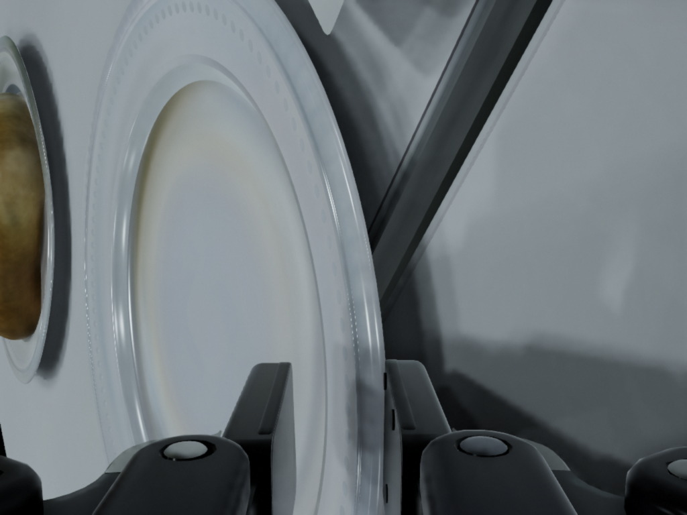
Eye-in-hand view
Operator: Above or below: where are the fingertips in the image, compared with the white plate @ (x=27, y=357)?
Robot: Below.
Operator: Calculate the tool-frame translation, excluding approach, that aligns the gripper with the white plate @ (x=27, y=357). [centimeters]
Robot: Left: 16.9 centimeters, down: 5.9 centimeters.
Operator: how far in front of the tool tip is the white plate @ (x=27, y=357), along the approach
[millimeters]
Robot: About 265 millimeters.
